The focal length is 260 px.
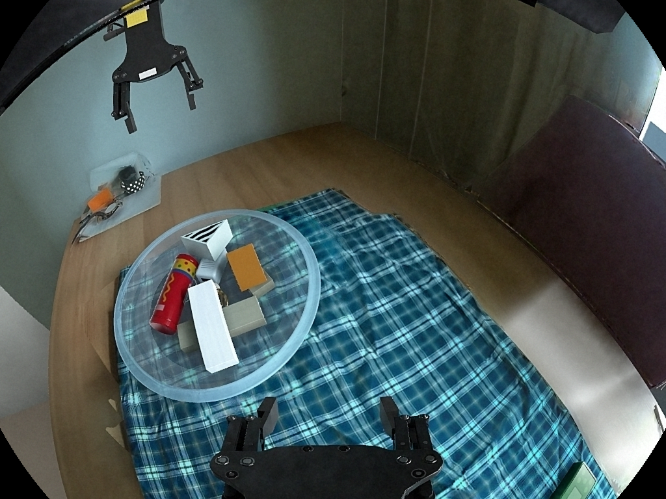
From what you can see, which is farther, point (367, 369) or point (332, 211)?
point (332, 211)

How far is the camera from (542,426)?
152mm

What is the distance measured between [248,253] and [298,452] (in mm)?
198

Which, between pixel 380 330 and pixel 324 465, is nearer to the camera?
pixel 324 465

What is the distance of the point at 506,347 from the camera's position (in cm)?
21.5

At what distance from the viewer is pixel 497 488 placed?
122 mm

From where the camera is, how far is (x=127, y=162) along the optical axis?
0.379 m

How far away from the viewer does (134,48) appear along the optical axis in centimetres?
15.8

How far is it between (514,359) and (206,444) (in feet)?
0.987

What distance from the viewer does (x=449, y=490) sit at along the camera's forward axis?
0.428ft

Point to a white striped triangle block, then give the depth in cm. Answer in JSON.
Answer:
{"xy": [204, 245], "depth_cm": 24.9}

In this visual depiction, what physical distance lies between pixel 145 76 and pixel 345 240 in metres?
0.309

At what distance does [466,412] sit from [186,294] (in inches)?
11.70

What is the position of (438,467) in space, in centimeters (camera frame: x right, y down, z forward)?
(3.8, 7.9, 6.6)

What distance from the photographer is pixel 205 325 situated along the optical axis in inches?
8.14

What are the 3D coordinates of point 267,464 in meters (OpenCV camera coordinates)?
(-0.025, 0.082, 0.074)

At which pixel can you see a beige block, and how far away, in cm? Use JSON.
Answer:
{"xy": [237, 322], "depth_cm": 22.5}

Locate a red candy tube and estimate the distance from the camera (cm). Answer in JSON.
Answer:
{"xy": [165, 324], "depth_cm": 20.5}

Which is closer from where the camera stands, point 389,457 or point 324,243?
point 389,457

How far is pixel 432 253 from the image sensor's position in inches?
12.02
